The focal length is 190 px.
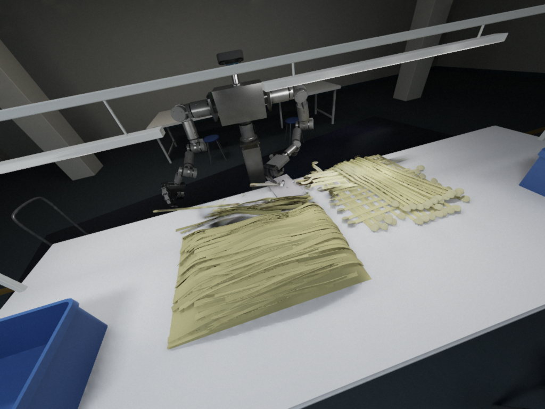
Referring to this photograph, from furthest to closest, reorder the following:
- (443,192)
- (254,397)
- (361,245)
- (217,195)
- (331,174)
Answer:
(217,195) → (331,174) → (443,192) → (361,245) → (254,397)

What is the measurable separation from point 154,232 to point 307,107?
138.8 cm

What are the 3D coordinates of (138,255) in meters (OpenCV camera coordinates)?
(-0.825, 0.315, 1.161)

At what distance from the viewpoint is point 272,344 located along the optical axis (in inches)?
28.72

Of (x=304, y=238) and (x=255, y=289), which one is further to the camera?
(x=304, y=238)

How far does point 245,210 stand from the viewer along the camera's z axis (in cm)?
130.1

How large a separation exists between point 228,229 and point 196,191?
7.444 ft

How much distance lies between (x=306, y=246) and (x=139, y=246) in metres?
1.086

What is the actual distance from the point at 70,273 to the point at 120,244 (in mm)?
276

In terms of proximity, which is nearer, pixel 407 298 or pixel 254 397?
pixel 254 397

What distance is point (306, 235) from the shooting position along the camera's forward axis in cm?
87.4

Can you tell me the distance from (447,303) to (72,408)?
1.422m

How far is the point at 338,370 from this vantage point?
64.9 centimetres

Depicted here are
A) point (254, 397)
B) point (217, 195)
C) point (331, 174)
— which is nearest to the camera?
point (254, 397)

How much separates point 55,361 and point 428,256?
5.006 ft

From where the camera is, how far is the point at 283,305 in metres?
0.808

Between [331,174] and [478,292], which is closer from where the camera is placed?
[478,292]

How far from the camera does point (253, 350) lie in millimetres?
724

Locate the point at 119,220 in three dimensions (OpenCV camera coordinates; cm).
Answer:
(-221.7, 23.5, 273.9)

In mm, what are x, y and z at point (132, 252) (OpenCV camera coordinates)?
(-880, 300, 1190)

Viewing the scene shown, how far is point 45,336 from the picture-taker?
813 millimetres

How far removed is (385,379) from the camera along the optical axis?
116.4cm

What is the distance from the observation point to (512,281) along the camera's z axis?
779 mm
